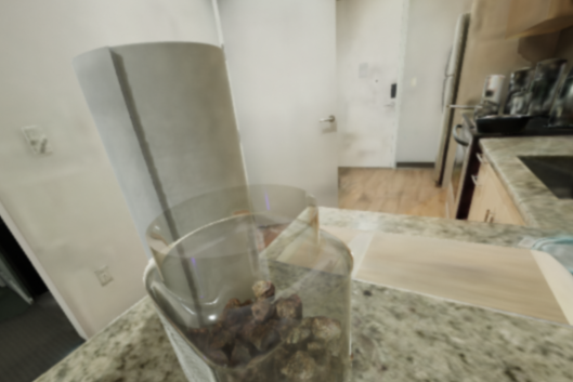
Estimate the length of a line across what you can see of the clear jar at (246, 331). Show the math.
Physical size ≈ 12.8 cm
Opposite edges: (179, 361), (350, 285)
Apparent size = √((350 − 179)² + (361 − 285)²) = 187 px
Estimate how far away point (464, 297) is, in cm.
40.3
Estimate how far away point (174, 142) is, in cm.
21.8
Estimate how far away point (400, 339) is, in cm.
25.5
